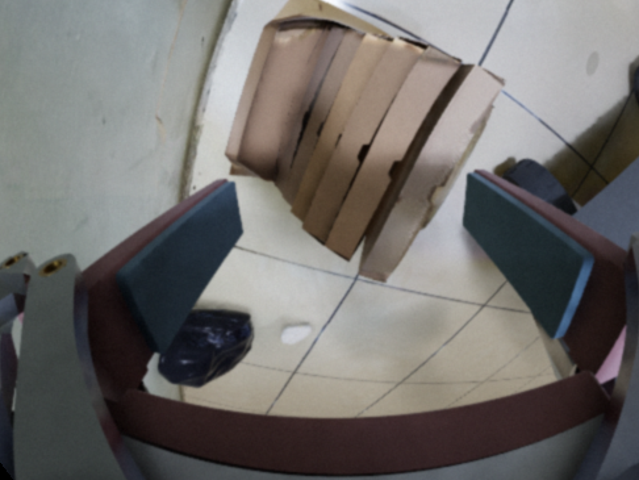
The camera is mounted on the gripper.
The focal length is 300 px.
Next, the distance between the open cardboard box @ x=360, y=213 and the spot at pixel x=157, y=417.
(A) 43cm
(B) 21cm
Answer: B
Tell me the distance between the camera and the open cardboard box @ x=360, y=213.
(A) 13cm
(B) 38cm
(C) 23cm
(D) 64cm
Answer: C
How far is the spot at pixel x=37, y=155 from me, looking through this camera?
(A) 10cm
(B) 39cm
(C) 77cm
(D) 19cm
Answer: A
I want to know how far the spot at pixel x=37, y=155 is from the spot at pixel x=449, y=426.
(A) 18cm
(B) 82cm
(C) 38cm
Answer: A
